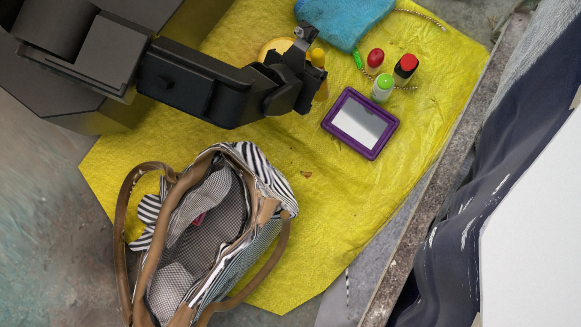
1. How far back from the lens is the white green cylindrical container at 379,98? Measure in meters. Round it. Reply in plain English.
It's roughly 1.2 m from the lens.
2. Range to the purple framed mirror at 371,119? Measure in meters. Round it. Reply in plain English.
Maybe 1.3 m.
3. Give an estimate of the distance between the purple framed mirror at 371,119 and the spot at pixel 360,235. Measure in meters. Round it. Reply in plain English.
Just about 0.2 m.
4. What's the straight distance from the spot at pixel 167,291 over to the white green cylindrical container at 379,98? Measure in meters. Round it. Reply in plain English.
Estimated: 0.5 m.
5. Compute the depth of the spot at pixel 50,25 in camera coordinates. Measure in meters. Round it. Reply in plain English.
Depth: 1.0 m.
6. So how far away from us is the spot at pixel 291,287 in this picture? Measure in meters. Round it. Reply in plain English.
1.3 m or so.
